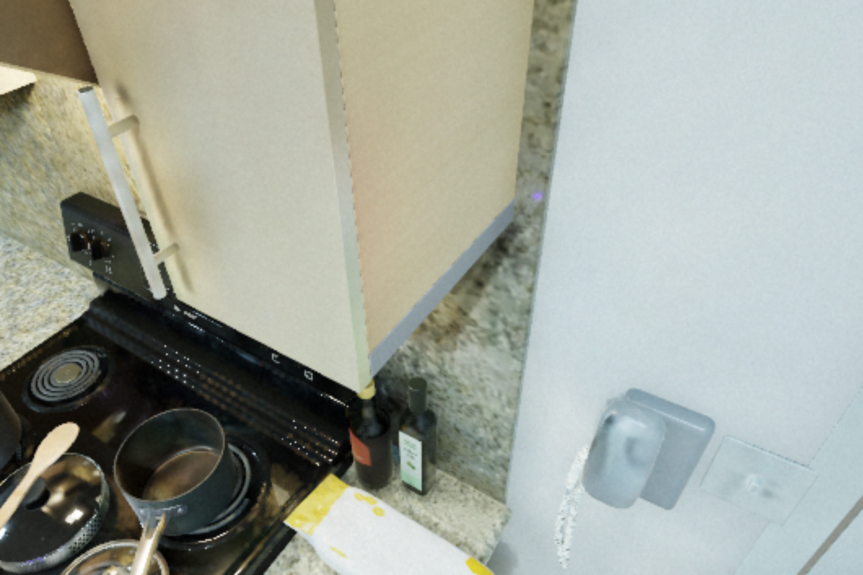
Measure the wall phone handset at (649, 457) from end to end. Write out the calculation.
Real span ≈ 13.2 cm
Endpoints: (594, 435), (691, 474)
Span in pixels = sqrt((691 - 594)^2 + (474 - 435)^2) = 105 px
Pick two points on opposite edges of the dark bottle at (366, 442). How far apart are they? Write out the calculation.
Real span ≈ 6.8 cm
Endpoints: (352, 444), (392, 441)
Span in pixels = sqrt((392 - 352)^2 + (444 - 441)^2) = 40 px
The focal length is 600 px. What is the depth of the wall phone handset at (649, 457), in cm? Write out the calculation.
Depth = focal length * real span / span in pixels = 600 * 13.2 / 105 = 75.4 cm
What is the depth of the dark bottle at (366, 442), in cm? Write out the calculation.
Depth = focal length * real span / span in pixels = 600 * 6.8 / 40 = 102.0 cm
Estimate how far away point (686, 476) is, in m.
0.755
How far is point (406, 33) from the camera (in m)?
0.397
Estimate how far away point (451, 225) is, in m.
0.563
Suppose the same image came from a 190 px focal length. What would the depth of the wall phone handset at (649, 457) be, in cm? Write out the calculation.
Depth = focal length * real span / span in pixels = 190 * 13.2 / 105 = 23.9 cm
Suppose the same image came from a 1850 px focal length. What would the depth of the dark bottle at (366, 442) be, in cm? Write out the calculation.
Depth = focal length * real span / span in pixels = 1850 * 6.8 / 40 = 314.5 cm
